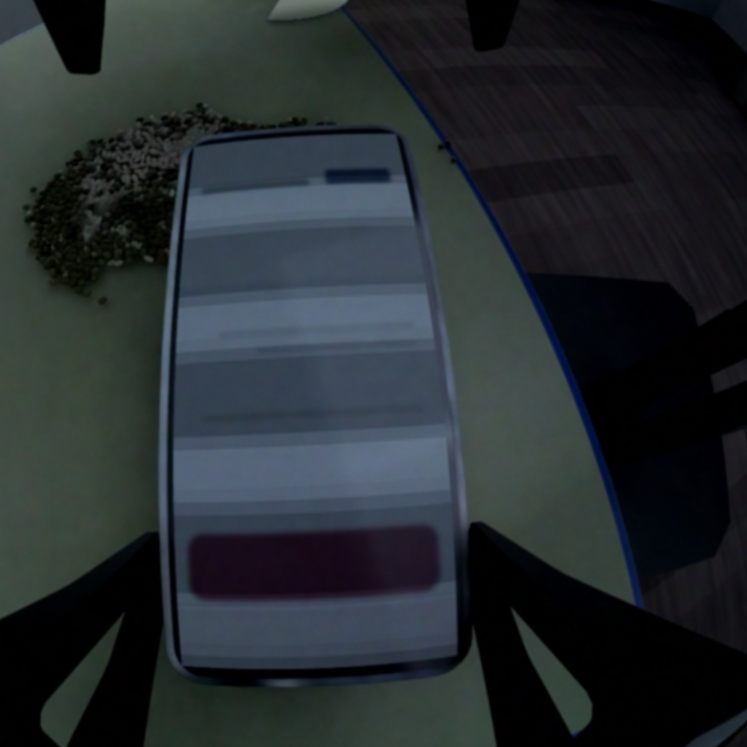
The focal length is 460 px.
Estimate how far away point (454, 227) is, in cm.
22.0
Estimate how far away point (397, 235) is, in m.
0.124
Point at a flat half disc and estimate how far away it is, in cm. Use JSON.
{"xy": [297, 6], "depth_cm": 28.1}
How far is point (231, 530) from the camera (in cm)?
10.5
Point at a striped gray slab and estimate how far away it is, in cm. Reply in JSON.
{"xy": [303, 579], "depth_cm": 10.2}
